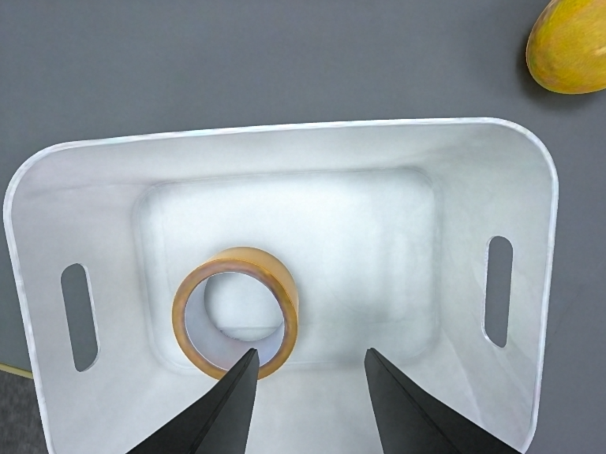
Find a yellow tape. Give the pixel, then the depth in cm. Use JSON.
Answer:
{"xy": [214, 347], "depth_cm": 21.9}

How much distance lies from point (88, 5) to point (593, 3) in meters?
0.345

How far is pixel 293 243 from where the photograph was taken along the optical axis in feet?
0.763

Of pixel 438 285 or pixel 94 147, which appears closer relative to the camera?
pixel 94 147

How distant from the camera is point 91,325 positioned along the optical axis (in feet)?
0.802

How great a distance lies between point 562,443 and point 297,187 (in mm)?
359

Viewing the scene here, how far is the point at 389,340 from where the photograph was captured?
24.6 cm

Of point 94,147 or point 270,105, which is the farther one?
point 270,105

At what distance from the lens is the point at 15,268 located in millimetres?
139

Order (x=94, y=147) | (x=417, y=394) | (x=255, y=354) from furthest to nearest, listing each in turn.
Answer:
(x=94, y=147) → (x=255, y=354) → (x=417, y=394)

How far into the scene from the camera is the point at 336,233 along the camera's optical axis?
23.2 centimetres

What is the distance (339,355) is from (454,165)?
7.29 inches

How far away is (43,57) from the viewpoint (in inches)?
8.37

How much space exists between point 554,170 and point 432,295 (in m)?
0.138

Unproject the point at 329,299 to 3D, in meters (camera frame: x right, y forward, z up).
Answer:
(0.023, 0.240, -0.064)

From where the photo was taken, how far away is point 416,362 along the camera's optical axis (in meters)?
0.242

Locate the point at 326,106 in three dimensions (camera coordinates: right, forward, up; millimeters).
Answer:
(19, 219, 98)

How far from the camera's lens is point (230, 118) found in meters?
0.220
